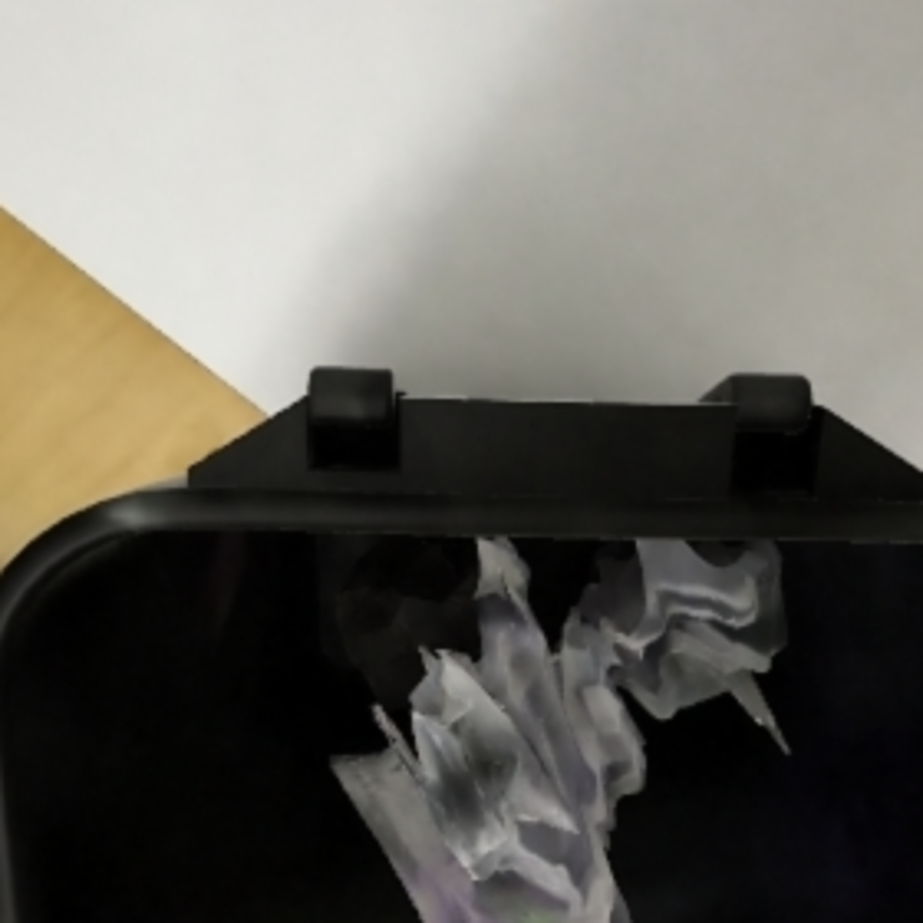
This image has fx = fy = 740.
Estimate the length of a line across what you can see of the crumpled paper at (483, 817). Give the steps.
Physical size ~ 7.2 cm
Endpoints: (408, 893), (616, 685)
Size in pixels = sqrt((616 - 408)**2 + (893 - 685)**2) = 294 px
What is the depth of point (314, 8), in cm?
24.8
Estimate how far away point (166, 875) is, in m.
0.18
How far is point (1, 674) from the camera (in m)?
0.12
